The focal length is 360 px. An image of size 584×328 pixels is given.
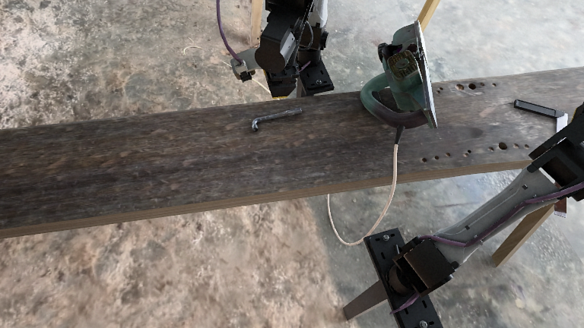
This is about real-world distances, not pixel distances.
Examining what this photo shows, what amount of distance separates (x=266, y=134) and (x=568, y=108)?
814 millimetres

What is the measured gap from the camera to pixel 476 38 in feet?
6.624

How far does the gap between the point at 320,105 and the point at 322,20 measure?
210mm

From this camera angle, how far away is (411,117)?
81.7cm

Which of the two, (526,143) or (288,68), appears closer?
(288,68)

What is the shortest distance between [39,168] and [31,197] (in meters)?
0.072

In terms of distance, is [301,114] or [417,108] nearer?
[417,108]

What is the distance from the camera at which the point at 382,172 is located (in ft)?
2.799

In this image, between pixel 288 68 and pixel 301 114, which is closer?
pixel 288 68

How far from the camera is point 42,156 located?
83.8cm

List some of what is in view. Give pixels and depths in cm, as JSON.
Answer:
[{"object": "try square", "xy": [534, 110], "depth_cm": 94.8}, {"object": "white power cord", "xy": [391, 197], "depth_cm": 84.6}]

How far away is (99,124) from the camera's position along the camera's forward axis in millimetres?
888

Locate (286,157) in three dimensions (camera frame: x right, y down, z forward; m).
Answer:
(-0.014, -0.016, 0.862)

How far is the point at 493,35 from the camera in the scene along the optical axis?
2044mm

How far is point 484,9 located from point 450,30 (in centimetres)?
33.4

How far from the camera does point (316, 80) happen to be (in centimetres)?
96.4

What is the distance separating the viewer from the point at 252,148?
870 millimetres

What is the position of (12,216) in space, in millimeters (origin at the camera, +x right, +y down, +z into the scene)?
(-599, 112, 769)
